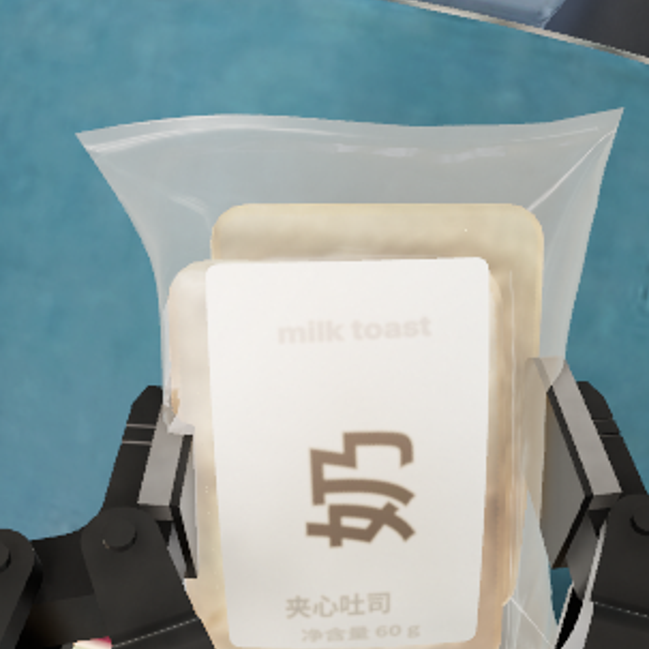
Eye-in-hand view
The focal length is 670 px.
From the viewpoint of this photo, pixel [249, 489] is 4.4 inches away.
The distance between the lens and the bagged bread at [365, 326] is 4.3 inches.
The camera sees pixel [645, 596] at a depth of 3.3 inches.
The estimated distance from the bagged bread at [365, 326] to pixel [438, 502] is 1.3 inches.
